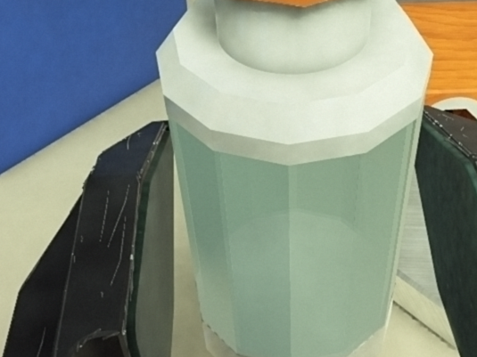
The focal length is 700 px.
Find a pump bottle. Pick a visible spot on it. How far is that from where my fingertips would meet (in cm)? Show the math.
Where the fingertips would meet: at (290, 124), depth ≈ 12.2 cm
Pump bottle: at (277, 78), depth ≈ 9.3 cm
Forward = object depth − fingertip depth = 9.3 − 12.2 = -2.9 cm
Right of the fingertips ≈ -0.2 cm
Down from the fingertips ≈ -0.3 cm
Total distance = √(forward² + right² + down²) = √((-2.9)² + (-0.2)² + (-0.3)²) = 2.9 cm
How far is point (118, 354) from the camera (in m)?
0.076
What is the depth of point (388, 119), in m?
0.093
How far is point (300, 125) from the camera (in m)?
0.090
